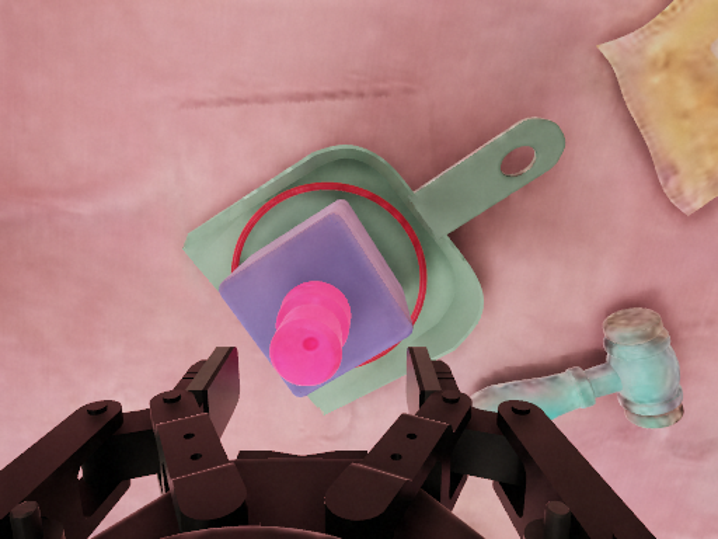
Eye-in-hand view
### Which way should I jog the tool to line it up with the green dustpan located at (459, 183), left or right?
Right

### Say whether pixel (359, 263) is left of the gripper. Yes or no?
No

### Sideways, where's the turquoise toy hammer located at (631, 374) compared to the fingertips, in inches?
Right by 6.6 in

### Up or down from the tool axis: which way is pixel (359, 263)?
Up

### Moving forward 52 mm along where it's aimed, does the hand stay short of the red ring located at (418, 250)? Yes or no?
Yes

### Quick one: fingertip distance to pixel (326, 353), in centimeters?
~0.8 cm

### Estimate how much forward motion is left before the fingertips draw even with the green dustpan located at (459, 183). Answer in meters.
~0.093 m

